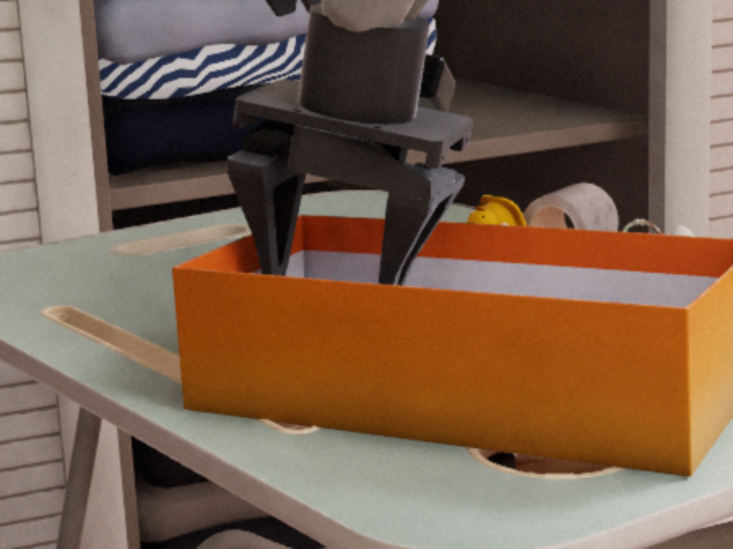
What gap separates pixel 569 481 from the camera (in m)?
0.67

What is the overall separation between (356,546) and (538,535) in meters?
0.07

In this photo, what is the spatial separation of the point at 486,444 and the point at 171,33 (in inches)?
33.55

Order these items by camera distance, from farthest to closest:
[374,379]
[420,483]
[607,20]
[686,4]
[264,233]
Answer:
[607,20], [686,4], [264,233], [374,379], [420,483]

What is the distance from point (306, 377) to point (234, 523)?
37.01 inches

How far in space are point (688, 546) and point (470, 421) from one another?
113.1 centimetres

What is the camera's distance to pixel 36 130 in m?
1.35

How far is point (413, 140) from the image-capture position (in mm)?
735

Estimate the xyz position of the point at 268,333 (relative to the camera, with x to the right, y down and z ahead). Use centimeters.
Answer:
(-4.5, 2.7, 73.6)

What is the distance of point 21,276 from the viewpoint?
103.7 centimetres

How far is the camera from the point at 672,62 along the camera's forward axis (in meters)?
1.62

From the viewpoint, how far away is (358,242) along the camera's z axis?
85.0 cm

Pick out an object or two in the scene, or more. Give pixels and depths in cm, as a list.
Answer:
- orange box (654, 356): 65.8 cm

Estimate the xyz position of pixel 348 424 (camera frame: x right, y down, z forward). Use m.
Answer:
(-0.008, 0.068, 0.730)

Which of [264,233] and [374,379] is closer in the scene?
[374,379]

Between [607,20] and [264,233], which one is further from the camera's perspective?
[607,20]

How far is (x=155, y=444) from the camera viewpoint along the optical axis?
0.75 meters

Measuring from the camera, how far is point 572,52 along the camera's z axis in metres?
1.82
